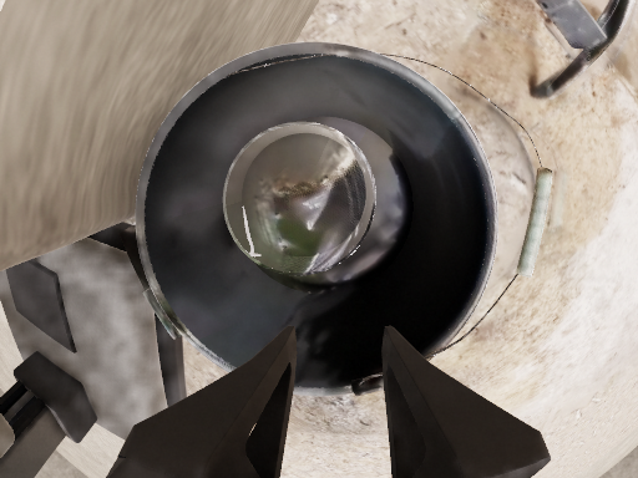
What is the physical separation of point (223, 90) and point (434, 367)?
218 mm

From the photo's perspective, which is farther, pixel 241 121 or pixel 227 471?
pixel 241 121

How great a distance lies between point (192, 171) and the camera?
0.825ft

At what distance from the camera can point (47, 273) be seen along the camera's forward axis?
273mm

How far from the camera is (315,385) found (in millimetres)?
246

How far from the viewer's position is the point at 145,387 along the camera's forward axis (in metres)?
0.35

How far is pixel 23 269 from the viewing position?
10.99 inches

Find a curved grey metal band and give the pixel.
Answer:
(561, 86)

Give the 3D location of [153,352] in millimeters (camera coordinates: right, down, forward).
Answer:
(-250, 173, 360)

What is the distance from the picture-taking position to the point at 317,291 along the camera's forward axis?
0.38 m

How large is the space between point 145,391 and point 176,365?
0.09 meters

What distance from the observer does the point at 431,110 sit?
17.9 cm

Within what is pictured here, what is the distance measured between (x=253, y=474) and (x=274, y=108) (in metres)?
0.29

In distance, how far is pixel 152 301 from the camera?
22.8 cm

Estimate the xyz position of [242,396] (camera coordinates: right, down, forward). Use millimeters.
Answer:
(-17, 36, 57)

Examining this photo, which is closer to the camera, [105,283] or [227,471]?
[227,471]

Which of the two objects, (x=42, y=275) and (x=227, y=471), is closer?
(x=227, y=471)

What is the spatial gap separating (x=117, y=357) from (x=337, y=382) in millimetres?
310
